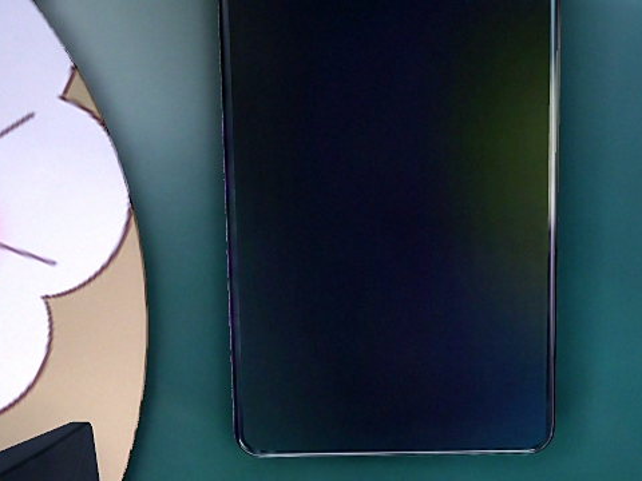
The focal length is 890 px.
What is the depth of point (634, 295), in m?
0.199
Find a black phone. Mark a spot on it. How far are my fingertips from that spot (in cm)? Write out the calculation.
Where the fingertips would meet: pixel (401, 449), depth ~ 13.0 cm
Black phone: pixel (443, 293), depth ~ 18.9 cm
Forward = object depth - fingertip depth = 18.9 - 13.0 = 5.9 cm
Right of the fingertips ~ 1.1 cm
Down from the fingertips ~ -1.9 cm
Straight-line distance = sqrt(forward**2 + right**2 + down**2) = sqrt(5.9**2 + 1.1**2 + (-1.9)**2) = 6.3 cm
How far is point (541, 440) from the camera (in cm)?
19.3
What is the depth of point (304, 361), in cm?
19.1
